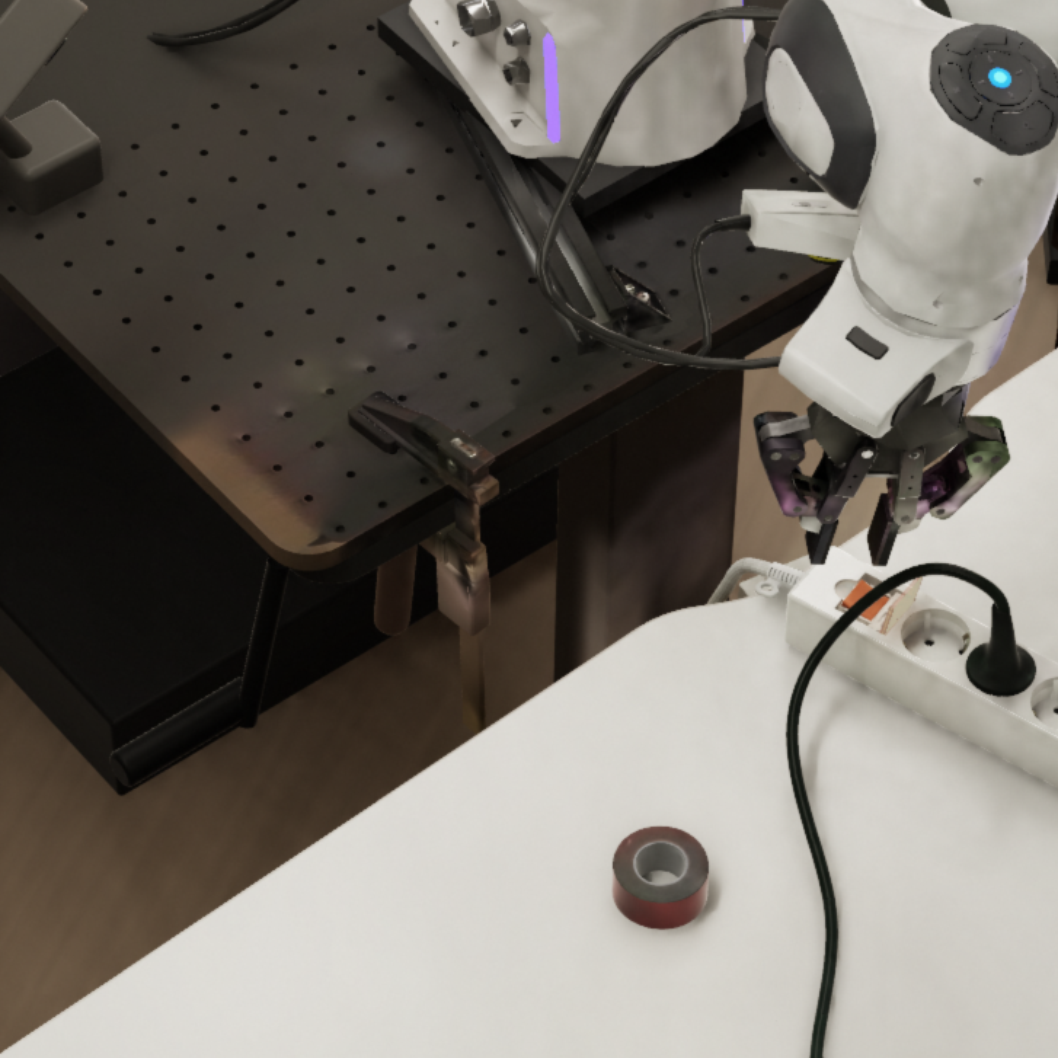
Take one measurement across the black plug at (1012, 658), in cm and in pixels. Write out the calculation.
Real size ≈ 3.3 cm
Endpoints: (982, 644), (1035, 669)
Size in pixels = √((1035 − 982)² + (669 − 644)²) = 59 px
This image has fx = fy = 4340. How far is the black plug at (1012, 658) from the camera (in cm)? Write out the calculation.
Depth = focal length × real size / size in pixels = 4340 × 3.3 / 59 = 242.7 cm
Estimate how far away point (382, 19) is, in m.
2.677
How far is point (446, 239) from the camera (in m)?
2.612
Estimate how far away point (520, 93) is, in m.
2.624
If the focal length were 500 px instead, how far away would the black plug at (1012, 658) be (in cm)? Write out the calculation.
Depth = focal length × real size / size in pixels = 500 × 3.3 / 59 = 28.0 cm
